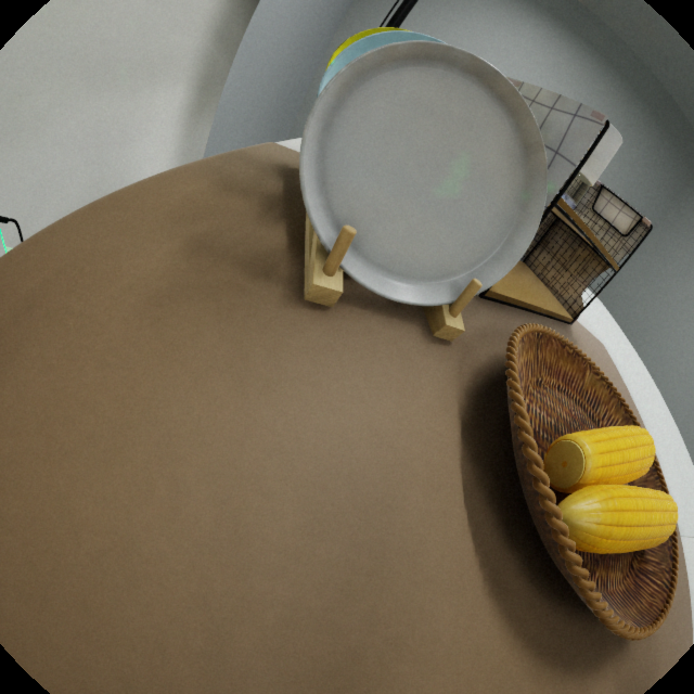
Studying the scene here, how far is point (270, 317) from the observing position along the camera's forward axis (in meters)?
0.17

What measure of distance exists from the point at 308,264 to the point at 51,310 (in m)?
0.16

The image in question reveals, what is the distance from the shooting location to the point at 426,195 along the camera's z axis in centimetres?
18.9

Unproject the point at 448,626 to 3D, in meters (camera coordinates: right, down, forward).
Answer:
(0.042, 0.115, 0.088)

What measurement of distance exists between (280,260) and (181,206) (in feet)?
0.31

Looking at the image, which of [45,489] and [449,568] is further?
[449,568]

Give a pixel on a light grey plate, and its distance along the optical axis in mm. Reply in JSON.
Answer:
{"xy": [465, 161], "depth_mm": 180}

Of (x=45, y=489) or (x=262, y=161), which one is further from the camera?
(x=262, y=161)

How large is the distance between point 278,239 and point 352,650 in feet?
0.80

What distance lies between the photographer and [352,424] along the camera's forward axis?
0.14 meters

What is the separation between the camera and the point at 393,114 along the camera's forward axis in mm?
157

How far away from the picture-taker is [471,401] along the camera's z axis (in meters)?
0.19

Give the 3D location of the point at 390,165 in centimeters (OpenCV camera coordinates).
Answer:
(2.8, -11.4, 17.4)

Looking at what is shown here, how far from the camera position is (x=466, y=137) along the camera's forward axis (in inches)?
6.72

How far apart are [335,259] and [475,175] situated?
0.12m

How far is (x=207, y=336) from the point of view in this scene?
0.456ft

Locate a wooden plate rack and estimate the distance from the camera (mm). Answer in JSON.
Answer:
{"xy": [321, 268], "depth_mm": 183}

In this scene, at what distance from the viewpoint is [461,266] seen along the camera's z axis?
0.727 feet
